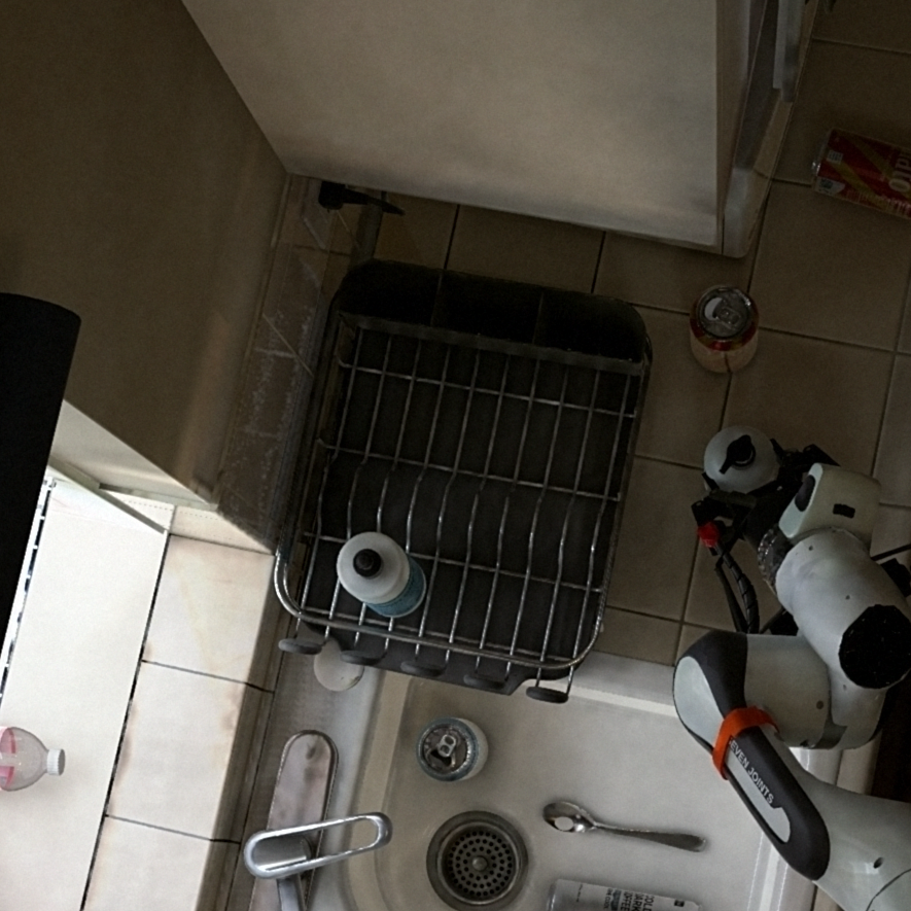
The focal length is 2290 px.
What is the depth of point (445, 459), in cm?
230.6
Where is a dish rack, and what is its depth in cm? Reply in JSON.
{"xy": [514, 444], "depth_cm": 229.7}
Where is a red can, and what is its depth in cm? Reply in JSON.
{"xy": [887, 174], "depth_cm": 224.4}
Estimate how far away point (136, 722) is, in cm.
224.6
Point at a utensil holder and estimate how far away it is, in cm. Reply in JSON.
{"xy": [384, 289], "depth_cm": 229.1}
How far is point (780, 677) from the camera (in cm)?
192.7
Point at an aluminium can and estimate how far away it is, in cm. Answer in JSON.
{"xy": [442, 756], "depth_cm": 236.5}
